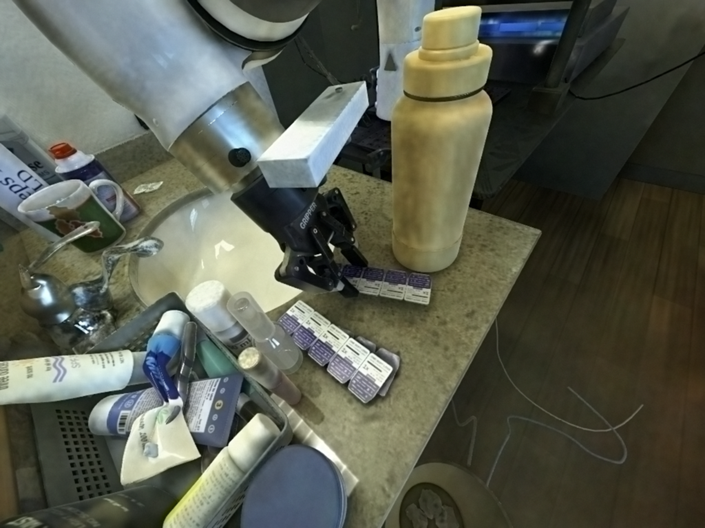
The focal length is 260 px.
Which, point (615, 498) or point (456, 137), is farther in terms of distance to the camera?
point (615, 498)

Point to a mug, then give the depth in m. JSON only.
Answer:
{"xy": [80, 201], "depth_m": 0.429}

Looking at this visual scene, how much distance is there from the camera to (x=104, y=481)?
233mm

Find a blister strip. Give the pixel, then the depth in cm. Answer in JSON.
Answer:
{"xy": [395, 282], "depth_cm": 32.3}

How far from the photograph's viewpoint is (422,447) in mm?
233

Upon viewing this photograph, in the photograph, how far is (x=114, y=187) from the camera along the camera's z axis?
48.6 cm

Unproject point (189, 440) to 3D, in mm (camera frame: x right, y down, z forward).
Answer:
(-149, 161, 235)

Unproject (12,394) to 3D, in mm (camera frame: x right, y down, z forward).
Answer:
(-275, 106, 208)

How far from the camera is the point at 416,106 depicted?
0.221m

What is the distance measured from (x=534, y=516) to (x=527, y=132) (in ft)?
3.475

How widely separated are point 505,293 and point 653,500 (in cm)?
102.7

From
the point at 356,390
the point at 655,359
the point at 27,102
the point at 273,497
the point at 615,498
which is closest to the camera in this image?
the point at 273,497

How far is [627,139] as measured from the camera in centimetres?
131.3

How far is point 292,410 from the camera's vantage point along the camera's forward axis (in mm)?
267

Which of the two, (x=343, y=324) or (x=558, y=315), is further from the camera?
(x=558, y=315)

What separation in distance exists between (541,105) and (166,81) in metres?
0.778

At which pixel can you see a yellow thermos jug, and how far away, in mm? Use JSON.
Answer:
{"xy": [424, 151], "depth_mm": 232}

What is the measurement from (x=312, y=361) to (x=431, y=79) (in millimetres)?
295

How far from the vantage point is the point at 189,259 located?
0.608 m

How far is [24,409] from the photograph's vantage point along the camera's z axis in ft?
0.785
